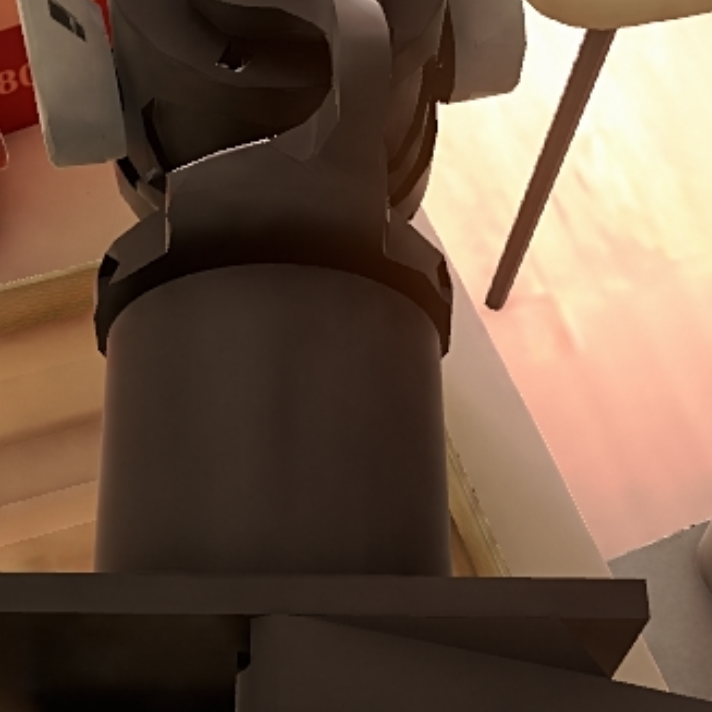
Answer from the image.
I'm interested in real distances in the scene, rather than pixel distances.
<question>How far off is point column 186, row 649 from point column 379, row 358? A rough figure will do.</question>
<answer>~5 cm.</answer>
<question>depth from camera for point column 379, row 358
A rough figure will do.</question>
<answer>~25 cm.</answer>
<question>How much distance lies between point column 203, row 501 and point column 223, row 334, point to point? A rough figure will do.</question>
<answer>~3 cm.</answer>
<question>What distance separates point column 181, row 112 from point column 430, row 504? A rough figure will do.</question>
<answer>~9 cm.</answer>
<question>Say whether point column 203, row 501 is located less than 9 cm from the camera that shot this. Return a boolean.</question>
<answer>False</answer>
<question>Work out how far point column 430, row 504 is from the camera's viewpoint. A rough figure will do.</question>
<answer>~25 cm.</answer>
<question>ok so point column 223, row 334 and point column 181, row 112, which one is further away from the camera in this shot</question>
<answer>Point column 181, row 112.</answer>
